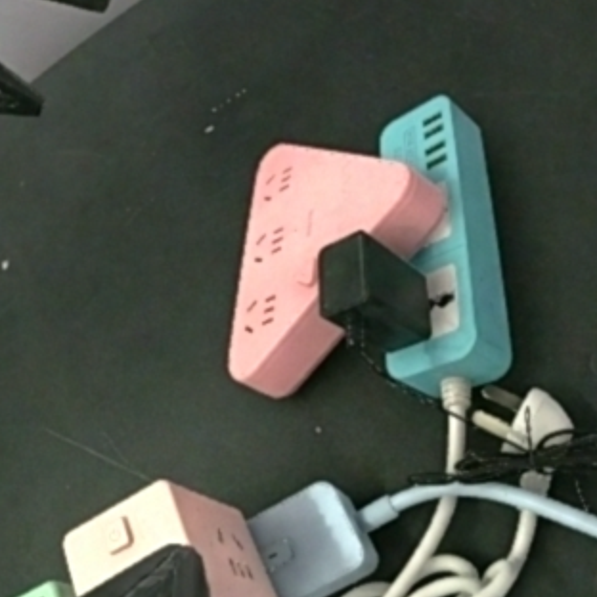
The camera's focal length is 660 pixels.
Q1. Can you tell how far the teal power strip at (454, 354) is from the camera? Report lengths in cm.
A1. Roughly 27.6 centimeters.

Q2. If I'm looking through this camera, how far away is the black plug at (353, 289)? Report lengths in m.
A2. Roughly 0.264 meters.

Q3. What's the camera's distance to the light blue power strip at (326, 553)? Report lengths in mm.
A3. Roughly 270 millimeters.

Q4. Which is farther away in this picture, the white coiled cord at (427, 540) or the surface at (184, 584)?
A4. The white coiled cord at (427, 540).

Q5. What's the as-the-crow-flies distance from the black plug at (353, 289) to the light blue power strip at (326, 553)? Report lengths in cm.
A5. Roughly 11.4 centimeters.

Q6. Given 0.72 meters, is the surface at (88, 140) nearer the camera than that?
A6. Yes.

